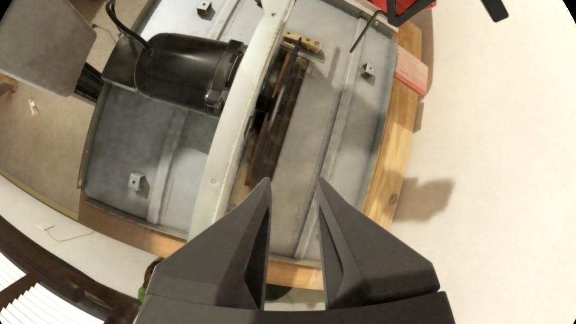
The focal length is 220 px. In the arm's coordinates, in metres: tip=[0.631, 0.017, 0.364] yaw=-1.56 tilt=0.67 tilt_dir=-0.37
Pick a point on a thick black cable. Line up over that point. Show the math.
Thick black cable: at (119, 24)
Going straight down, the gripper lands at: (244, 168)
Gap right in the image: about -0.196 m
Gap up in the image: about 0.204 m
Image right, in the arm's axes = (cos(yaw), sin(yaw)) = (cos(-1.56), sin(-1.56)) = (0.011, -1.000)
Image up, in the arm's axes = (-sin(yaw), cos(yaw)) = (1.000, 0.011)
Move = gap right * image right + gap up * image up = -0.196 * (0.011, -1.000) + 0.204 * (1.000, 0.011) = (0.202, 0.198) m
Target = tip + move = (0.631, 0.017) + (0.202, 0.198) = (0.833, 0.215) m
Distance to move = sqrt(0.202^2 + 0.198^2) = 0.283 m
Lined up before the move (within 0.02 m)? 0.283 >= 0.02, so no
